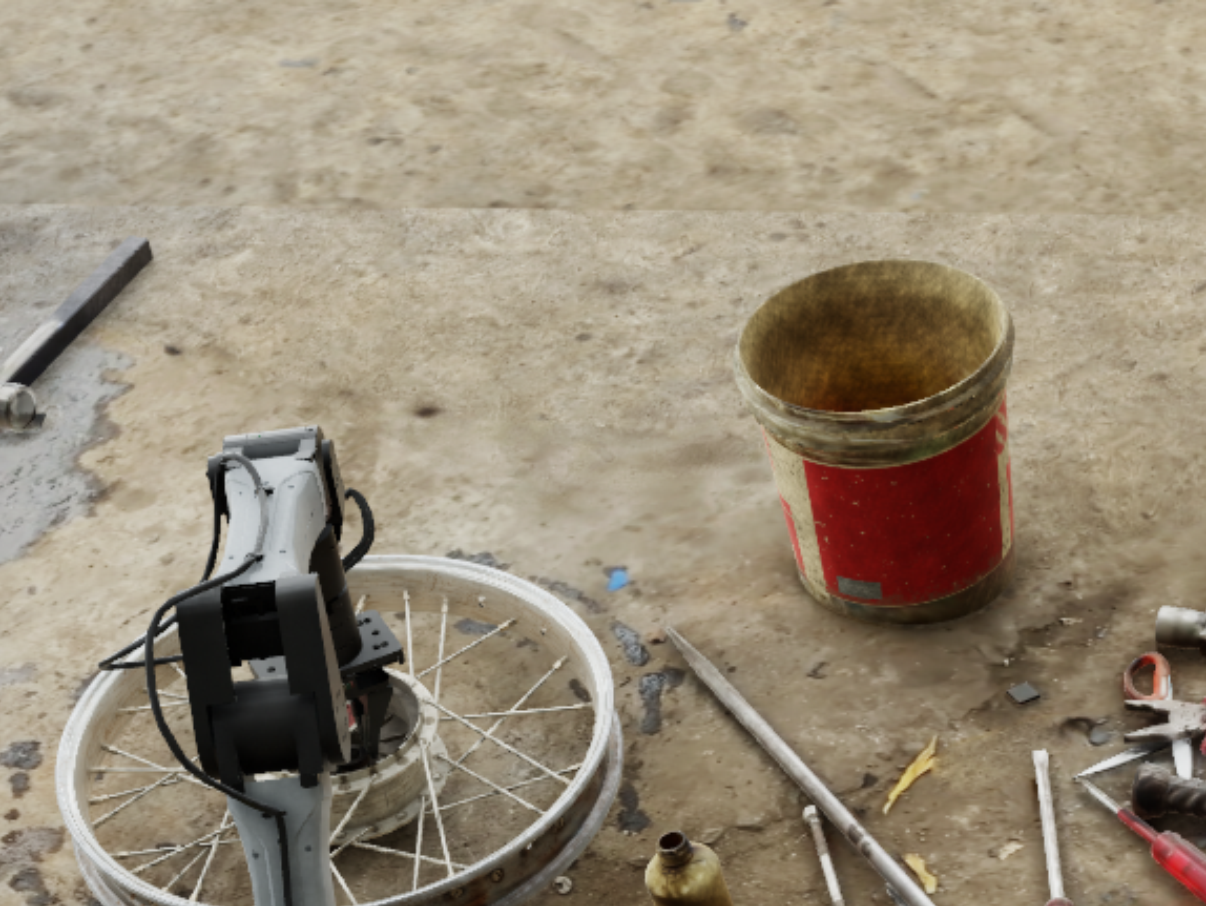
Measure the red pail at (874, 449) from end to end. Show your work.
True size: about 29.4 cm
Edges: (873, 259), (876, 620)
Size in pixels = sqrt((876 - 873)^2 + (620 - 259)^2) = 361 px
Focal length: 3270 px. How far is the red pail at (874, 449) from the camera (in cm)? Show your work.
Depth = focal length * true size / size in pixels = 3270 * 29.4 / 361 = 266.3 cm
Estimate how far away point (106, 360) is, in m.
3.049
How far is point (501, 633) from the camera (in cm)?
269.0
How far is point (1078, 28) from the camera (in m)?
3.418
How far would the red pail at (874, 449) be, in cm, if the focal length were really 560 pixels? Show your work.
Depth = focal length * true size / size in pixels = 560 * 29.4 / 361 = 45.6 cm
